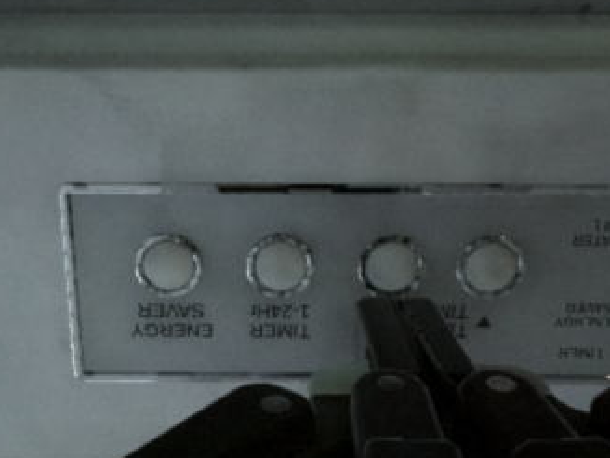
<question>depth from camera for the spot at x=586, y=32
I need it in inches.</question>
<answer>I'd estimate 7.4in.</answer>
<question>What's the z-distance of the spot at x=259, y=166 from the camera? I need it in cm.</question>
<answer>Roughly 17.9cm.</answer>
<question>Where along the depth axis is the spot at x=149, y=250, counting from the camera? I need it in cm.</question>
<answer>Approximately 18.2cm.</answer>
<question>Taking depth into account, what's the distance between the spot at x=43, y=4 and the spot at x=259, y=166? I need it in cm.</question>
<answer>Looks like 6.3cm.</answer>
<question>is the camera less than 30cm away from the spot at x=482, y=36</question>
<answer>yes</answer>
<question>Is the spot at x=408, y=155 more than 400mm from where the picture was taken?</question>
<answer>no</answer>
